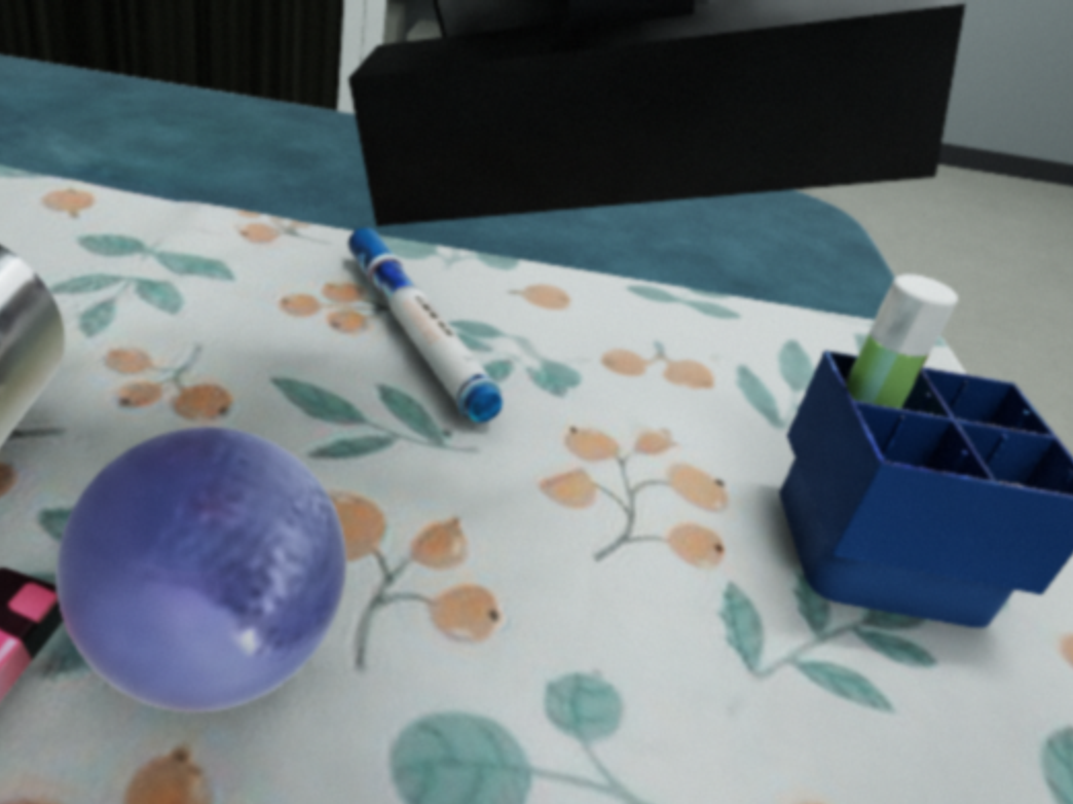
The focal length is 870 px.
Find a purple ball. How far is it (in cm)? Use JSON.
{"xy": [159, 582], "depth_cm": 17.4}
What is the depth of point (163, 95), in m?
0.591
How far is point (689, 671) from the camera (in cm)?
23.9
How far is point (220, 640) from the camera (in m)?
0.177
